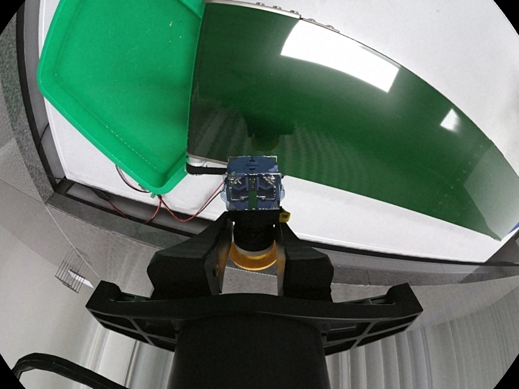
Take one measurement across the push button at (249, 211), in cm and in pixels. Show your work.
Real size ≈ 3.3 cm
Edge pixels: (228, 215), (282, 207)
Size in the image = √((282 − 228)² + (215 − 207)²) = 55 px
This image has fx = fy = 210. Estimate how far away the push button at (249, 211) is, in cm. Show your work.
Depth = focal length × real size ÷ size in the image = 210 × 3.3 ÷ 55 = 12.6 cm
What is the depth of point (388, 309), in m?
0.067
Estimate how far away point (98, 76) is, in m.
0.198
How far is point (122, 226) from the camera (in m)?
0.299
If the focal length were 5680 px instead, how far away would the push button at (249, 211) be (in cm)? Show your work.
Depth = focal length × real size ÷ size in the image = 5680 × 3.3 ÷ 55 = 340.8 cm
